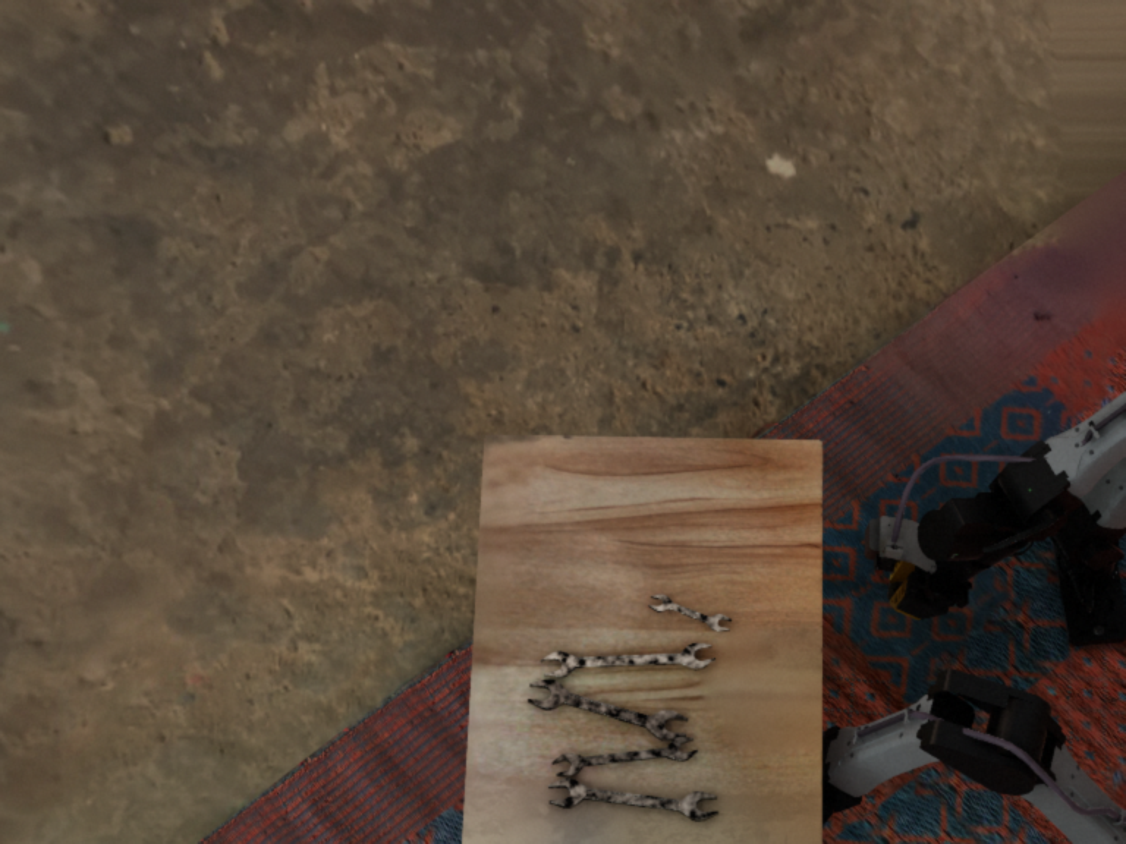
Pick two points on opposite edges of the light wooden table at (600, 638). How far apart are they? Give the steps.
Physical size ≈ 37.3 cm
Opposite edges: (473, 638), (822, 638)
Size in the image = 822 - 473 = 349 px
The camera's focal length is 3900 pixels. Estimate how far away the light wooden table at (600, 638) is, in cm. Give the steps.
Distance = focal length · physical size / size in the image = 3900 · 37.3 / 349 = 416.8 cm
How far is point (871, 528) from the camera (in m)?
4.390
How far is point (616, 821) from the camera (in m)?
4.064
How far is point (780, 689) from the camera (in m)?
4.140
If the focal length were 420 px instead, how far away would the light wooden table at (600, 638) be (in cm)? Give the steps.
Distance = focal length · physical size / size in the image = 420 · 37.3 / 349 = 44.9 cm
